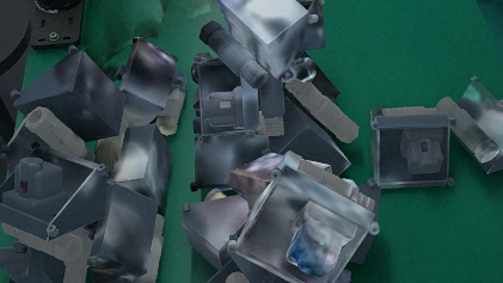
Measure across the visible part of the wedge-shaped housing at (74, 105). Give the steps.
Actual size ~ 10.1 cm
Edge pixels: (40, 137), (106, 76)
Size in the image = sqrt((106 - 40)**2 + (137 - 76)**2) = 90 px
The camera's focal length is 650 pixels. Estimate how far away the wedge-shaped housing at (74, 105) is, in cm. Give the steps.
Depth = focal length * actual size / size in the image = 650 * 10.1 / 90 = 72.9 cm
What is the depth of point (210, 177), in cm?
74.8
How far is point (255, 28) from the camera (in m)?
0.656
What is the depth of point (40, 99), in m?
0.675
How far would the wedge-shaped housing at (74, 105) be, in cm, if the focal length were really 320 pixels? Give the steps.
Depth = focal length * actual size / size in the image = 320 * 10.1 / 90 = 35.9 cm
